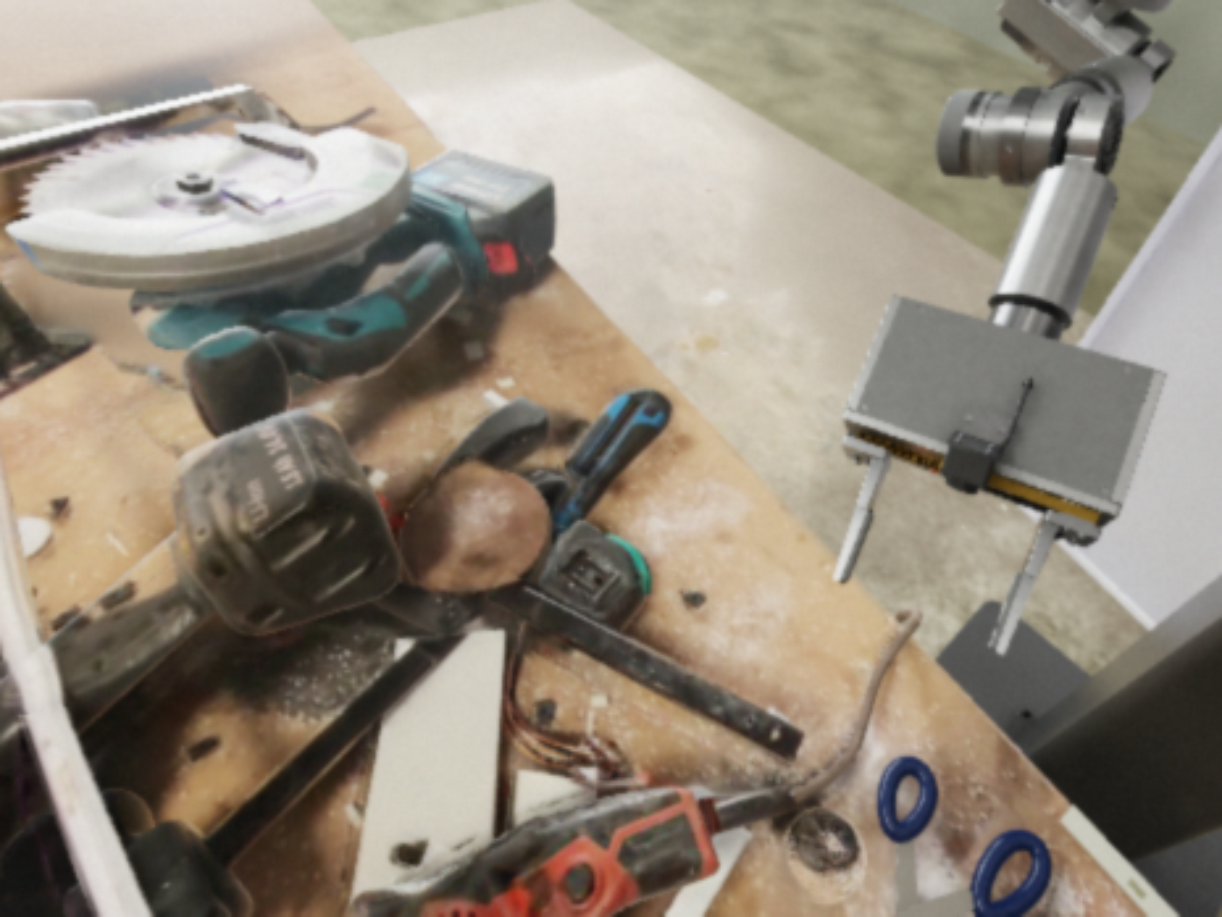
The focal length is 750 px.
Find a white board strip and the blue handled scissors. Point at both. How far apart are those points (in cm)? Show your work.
White board strip: at (429, 739), depth ≈ 38.5 cm
Blue handled scissors: at (907, 826), depth ≈ 39.1 cm
Gap across the image ≈ 25.1 cm
Depth gap = 39.1 - 38.5 = 0.6 cm
Distance = √(gap across the image² + depth gap²) = √(25.1² + 0.6²) = 25.1 cm
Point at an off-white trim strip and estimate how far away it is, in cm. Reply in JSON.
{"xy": [1105, 860], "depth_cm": 39.3}
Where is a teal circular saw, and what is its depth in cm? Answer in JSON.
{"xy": [279, 240], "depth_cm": 41.5}
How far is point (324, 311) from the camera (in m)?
0.472
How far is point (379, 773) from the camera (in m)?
0.372
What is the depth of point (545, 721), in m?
0.411
